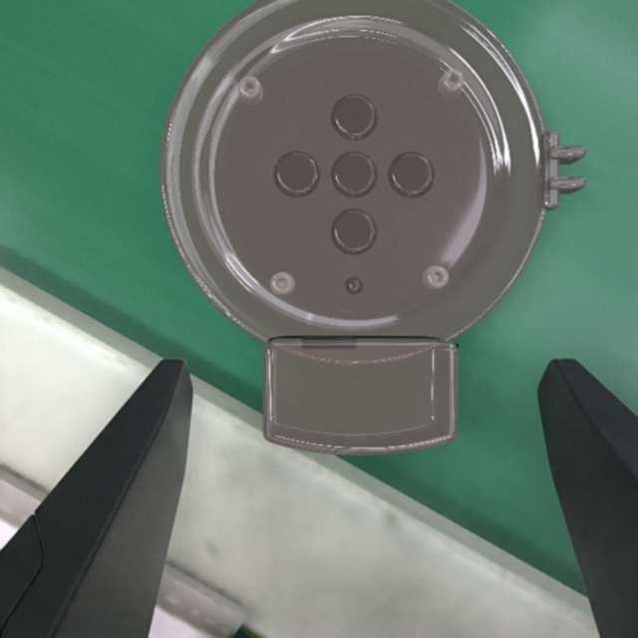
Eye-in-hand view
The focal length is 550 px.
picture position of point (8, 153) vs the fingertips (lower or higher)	higher
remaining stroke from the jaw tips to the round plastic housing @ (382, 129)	6 centimeters
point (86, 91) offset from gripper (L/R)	left by 7 centimeters
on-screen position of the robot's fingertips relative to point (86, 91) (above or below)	below
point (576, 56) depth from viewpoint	14 centimeters
